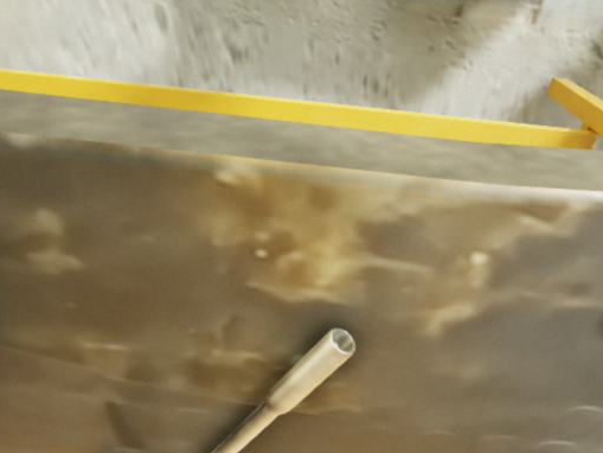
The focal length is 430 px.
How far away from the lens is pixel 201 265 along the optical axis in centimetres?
15.4

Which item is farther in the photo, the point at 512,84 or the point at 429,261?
the point at 512,84

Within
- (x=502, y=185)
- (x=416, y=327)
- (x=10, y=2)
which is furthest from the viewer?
(x=10, y=2)

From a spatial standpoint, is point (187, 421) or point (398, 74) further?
point (398, 74)

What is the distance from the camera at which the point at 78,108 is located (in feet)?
0.529

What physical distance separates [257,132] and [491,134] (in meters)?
0.829

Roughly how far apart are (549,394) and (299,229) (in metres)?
0.135

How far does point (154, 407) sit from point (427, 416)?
0.128 meters

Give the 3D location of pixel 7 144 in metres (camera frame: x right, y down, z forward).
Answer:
(-0.085, -0.023, 0.139)

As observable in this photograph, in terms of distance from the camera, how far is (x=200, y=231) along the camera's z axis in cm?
14.7

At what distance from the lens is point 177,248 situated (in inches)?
5.97

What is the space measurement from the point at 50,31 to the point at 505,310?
4.194 ft

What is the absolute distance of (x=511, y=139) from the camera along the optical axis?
33.75 inches

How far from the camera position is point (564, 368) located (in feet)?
0.531

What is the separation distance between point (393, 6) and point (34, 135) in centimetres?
102.2

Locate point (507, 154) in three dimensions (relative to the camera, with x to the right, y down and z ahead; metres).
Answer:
(0.075, -0.026, 0.149)

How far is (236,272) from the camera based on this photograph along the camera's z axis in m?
0.154

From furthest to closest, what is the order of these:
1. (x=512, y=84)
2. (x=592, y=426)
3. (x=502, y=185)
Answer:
(x=512, y=84)
(x=592, y=426)
(x=502, y=185)

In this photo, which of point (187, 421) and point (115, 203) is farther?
point (187, 421)

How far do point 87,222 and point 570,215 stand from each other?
0.513 feet

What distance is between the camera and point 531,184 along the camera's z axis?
0.423ft

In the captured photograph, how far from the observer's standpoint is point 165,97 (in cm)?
90.9

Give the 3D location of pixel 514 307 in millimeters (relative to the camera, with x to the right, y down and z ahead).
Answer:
(80, 30, 149)
